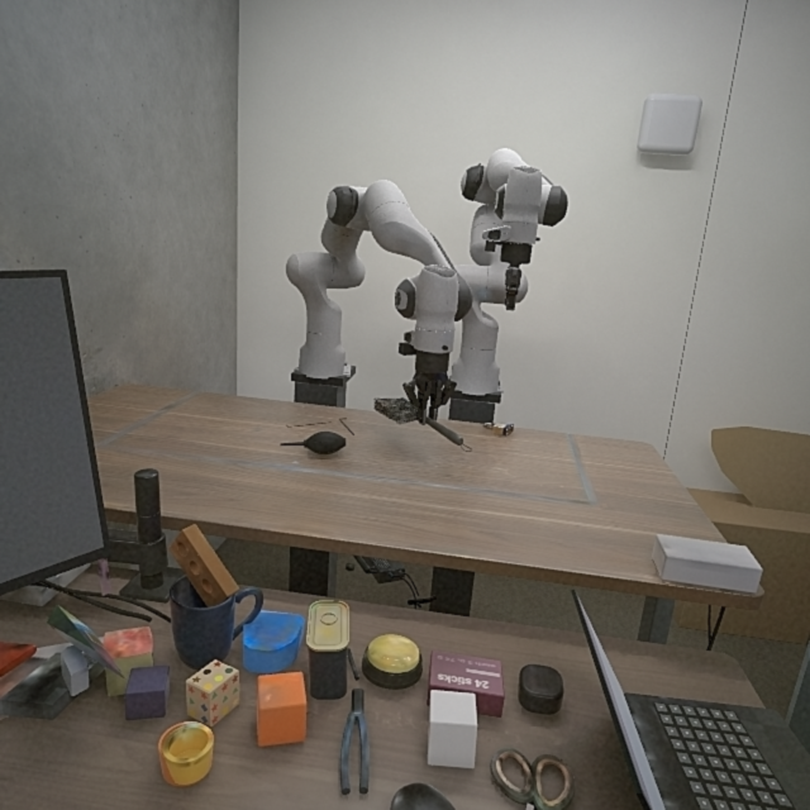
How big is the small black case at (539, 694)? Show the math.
True span ≈ 6.3 cm
Edge pixels: (537, 713), (543, 666)
Apparent span = sqrt((543 - 537)^2 + (713 - 666)^2) = 47 px
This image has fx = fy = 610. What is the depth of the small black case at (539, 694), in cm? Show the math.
Distance from the camera = focal length * true span / apparent span = 610 * 6.3 / 47 = 81.8 cm
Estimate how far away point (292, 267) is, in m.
1.818
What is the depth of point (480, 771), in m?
0.688
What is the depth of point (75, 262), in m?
1.504
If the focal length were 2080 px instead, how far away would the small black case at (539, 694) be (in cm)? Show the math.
Distance from the camera = focal length * true span / apparent span = 2080 * 6.3 / 47 = 278.8 cm
